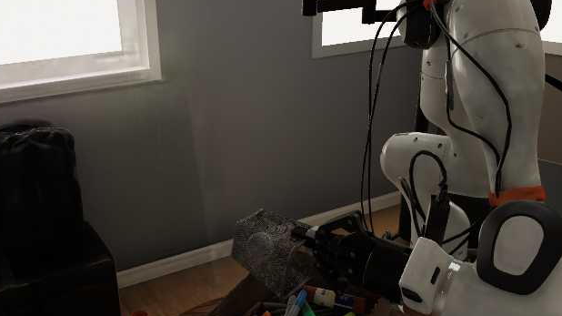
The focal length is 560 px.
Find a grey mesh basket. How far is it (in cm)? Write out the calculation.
Location: (243, 233)
Edge pixels: (244, 217), (312, 276)
Size in the image = sqrt((312 - 244)**2 + (276 - 217)**2) = 90 px
Actual size ~ 14.6 cm
Distance from the camera = focal length * actual size / size in the image = 560 * 14.6 / 90 = 90.8 cm
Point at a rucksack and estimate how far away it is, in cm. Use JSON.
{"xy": [36, 163], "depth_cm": 206.9}
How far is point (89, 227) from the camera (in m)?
2.40
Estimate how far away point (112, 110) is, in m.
2.46
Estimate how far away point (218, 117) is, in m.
2.73
